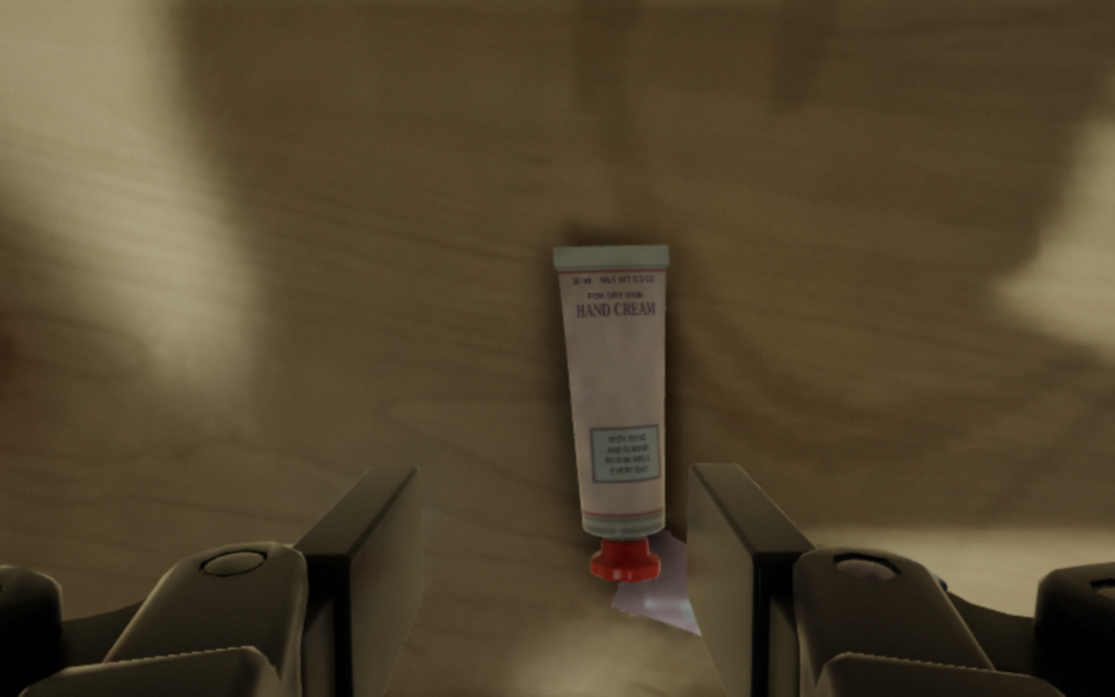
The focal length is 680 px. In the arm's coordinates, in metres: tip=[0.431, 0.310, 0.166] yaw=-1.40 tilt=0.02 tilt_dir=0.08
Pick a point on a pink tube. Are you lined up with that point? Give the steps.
Pink tube: pixel (630, 492)
Going straight down, the gripper lands at: (555, 434)
Gap right in the image ≈ 0.018 m
Gap up in the image ≈ -0.009 m
Image right, in the arm's axes = (cos(yaw), sin(yaw)) = (cos(-1.40), sin(-1.40)) = (0.170, -0.985)
Image up, in the arm's axes = (-sin(yaw), cos(yaw)) = (0.985, 0.170)
Move = gap right * image right + gap up * image up = 0.018 * (0.170, -0.985) + (-0.009) * (0.985, 0.170) = (-0.006, -0.019) m
Target = tip + move = (0.431, 0.310) + (-0.006, -0.019) = (0.425, 0.291) m
Distance to move = sqrt((-0.006)^2 + (-0.019)^2) = 0.01992 m
Lined up (within 0.02 m)? 0.01992 < 0.02, so yes
